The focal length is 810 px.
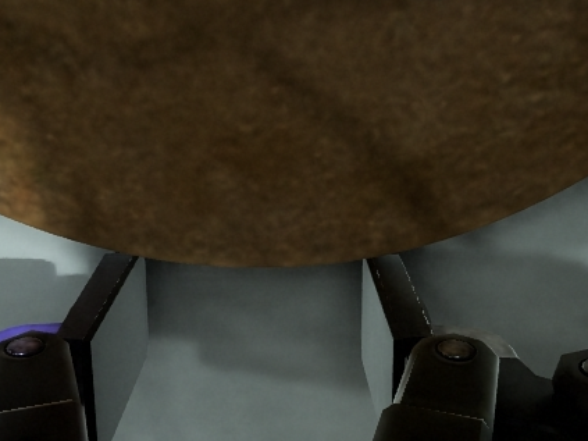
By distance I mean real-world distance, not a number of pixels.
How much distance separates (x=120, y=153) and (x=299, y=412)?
7.7 cm

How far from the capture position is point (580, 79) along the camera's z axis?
129 millimetres

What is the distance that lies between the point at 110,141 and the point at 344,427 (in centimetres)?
8.8

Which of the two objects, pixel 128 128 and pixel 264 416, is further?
pixel 264 416

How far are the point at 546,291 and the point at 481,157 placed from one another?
39 mm

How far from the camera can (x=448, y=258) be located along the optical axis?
156mm

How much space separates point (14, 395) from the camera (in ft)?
0.33

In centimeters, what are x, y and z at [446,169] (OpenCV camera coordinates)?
(2.6, -0.9, 13.8)

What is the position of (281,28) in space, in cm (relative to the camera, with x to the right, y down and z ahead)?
(-0.2, -2.9, 12.3)

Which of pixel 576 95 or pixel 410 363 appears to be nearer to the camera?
pixel 410 363

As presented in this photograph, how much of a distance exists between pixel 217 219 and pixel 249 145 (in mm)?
16

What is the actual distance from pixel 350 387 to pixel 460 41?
83mm

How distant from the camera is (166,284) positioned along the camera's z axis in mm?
159

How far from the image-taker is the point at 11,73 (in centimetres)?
12.7

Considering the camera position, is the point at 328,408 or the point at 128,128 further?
the point at 328,408

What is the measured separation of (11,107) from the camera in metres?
0.13

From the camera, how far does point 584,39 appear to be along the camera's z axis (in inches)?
4.91

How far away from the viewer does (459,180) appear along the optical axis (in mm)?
139

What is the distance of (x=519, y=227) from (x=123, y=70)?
0.255 feet

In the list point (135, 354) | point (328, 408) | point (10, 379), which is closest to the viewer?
point (10, 379)

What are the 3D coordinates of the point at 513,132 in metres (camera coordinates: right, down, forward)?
(0.036, -0.015, 0.134)

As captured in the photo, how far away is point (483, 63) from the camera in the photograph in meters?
0.13

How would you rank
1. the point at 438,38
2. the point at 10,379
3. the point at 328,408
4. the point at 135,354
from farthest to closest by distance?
the point at 328,408
the point at 135,354
the point at 438,38
the point at 10,379
